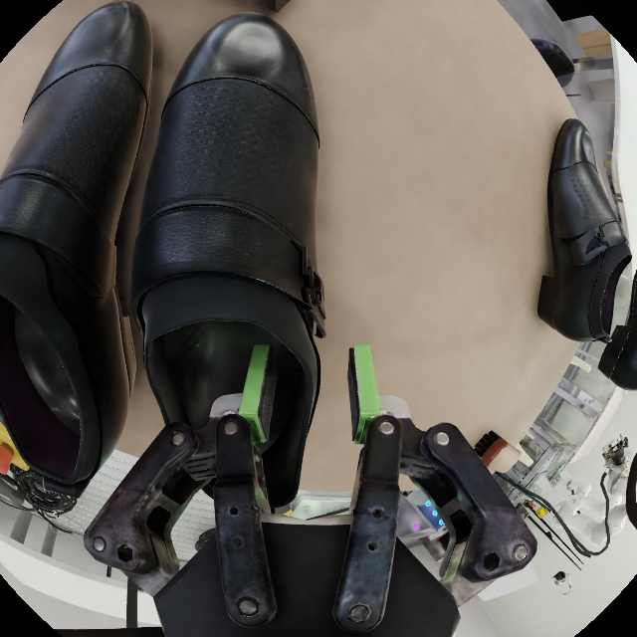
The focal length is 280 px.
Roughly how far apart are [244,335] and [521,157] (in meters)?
0.297

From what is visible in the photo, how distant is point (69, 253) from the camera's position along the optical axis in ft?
0.224

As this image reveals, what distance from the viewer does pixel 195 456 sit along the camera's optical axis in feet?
0.262

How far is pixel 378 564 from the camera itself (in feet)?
0.157

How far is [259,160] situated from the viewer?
0.095 m

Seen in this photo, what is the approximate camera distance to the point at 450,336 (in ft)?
0.794

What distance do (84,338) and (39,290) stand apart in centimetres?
2.9

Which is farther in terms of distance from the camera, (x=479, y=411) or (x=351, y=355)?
(x=479, y=411)

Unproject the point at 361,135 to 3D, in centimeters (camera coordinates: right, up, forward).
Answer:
(2.8, 11.9, 15.5)

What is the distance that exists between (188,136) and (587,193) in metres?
0.355

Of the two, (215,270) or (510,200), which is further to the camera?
(510,200)

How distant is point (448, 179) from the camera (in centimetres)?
18.4

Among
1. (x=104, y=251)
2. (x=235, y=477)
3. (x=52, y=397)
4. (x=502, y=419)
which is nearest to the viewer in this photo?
(x=235, y=477)

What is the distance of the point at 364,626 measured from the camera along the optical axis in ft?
0.114

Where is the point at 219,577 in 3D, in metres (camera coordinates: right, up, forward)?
(-0.026, -0.067, 0.048)

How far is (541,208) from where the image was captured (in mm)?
226

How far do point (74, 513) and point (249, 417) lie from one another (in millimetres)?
714
